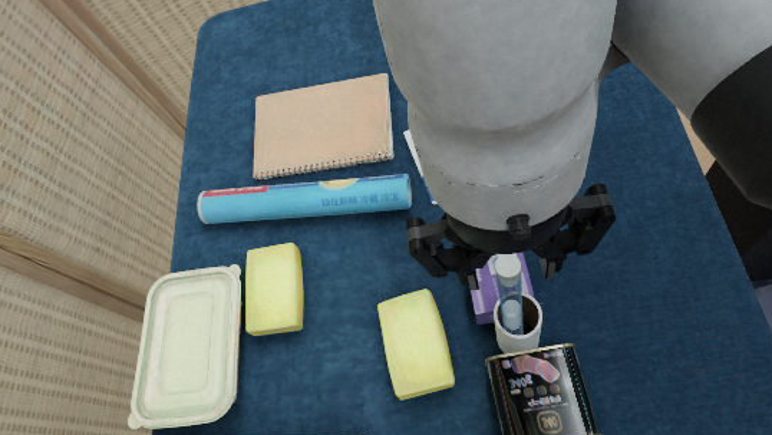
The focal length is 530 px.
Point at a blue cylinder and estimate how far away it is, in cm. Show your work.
Location: (401, 198)
Opposite edges: (196, 209), (411, 190)
Apparent size = sqrt((411 - 196)^2 + (209 - 190)^2) = 216 px
Actual size ≈ 29.9 cm
Distance = focal length * actual size / apparent size = 530 * 29.9 / 216 = 73.4 cm
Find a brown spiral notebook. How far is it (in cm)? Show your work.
Location: (337, 139)
Opposite edges: (254, 138), (389, 116)
Apparent size = sqrt((389 - 254)^2 + (138 - 116)^2) = 137 px
Actual size ≈ 21.0 cm
Distance = focal length * actual size / apparent size = 530 * 21.0 / 137 = 81.2 cm
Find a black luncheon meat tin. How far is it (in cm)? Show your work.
Location: (548, 384)
Opposite edges: (496, 409), (586, 388)
Apparent size = sqrt((586 - 496)^2 + (409 - 388)^2) = 92 px
Actual size ≈ 9.1 cm
Distance = focal length * actual size / apparent size = 530 * 9.1 / 92 = 52.4 cm
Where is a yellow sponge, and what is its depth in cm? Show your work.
Location: (419, 335)
Opposite edges: (403, 295), (427, 394)
Apparent size = sqrt((427 - 403)^2 + (394 - 295)^2) = 102 px
Actual size ≈ 11.1 cm
Distance = focal length * actual size / apparent size = 530 * 11.1 / 102 = 57.7 cm
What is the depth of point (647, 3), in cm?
18.3
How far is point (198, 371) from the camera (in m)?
0.610
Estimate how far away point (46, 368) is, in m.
0.969
